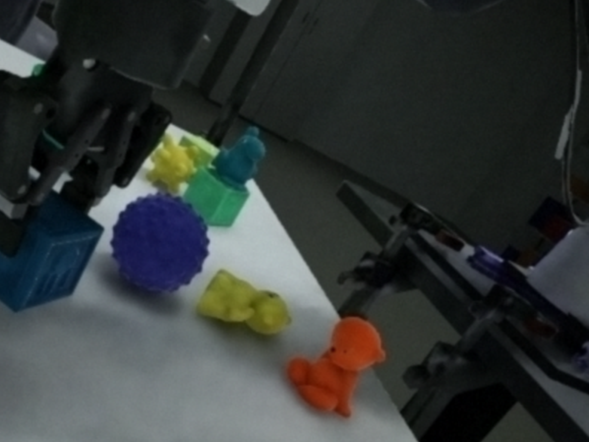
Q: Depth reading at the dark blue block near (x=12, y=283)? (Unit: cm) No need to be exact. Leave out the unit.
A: 35
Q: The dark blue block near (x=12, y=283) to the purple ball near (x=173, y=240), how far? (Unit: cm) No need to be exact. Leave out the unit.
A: 16
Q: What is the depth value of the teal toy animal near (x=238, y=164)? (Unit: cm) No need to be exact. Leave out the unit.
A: 76
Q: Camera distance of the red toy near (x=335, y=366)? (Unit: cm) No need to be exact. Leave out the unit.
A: 54
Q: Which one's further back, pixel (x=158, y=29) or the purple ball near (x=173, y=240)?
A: purple ball near (x=173, y=240)
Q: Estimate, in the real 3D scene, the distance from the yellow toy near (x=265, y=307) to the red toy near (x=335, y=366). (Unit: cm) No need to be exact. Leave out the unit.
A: 8
